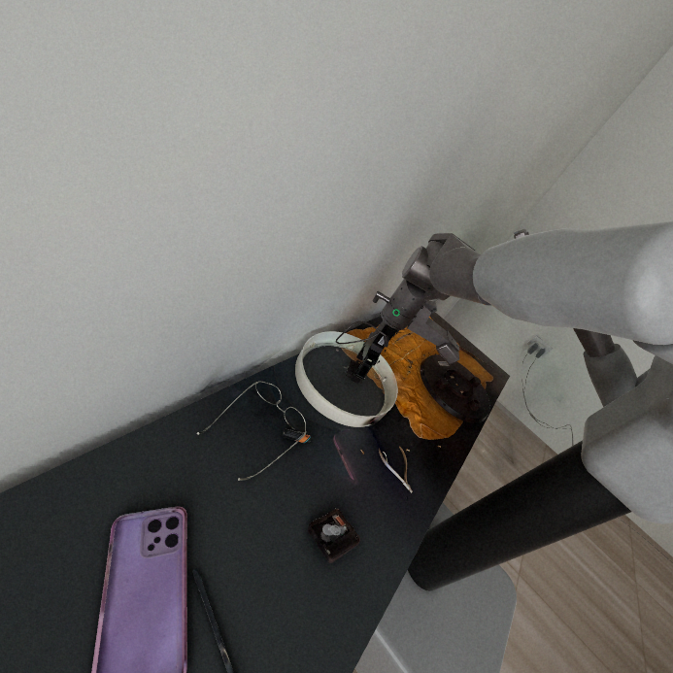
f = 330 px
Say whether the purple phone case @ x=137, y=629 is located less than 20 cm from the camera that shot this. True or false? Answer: false
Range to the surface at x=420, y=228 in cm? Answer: I'd estimate 79.1 cm.
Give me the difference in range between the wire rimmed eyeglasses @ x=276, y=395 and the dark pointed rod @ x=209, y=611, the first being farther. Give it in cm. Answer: Depth difference is 20.5 cm.
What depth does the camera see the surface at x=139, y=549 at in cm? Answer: It's 37.8 cm away.
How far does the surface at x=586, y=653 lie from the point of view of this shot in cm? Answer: 131.4 cm, roughly.
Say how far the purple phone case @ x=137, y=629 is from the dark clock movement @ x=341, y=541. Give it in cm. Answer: That's roughly 24.0 cm.
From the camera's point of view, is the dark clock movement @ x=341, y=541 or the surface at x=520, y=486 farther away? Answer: I'd go with the surface at x=520, y=486.
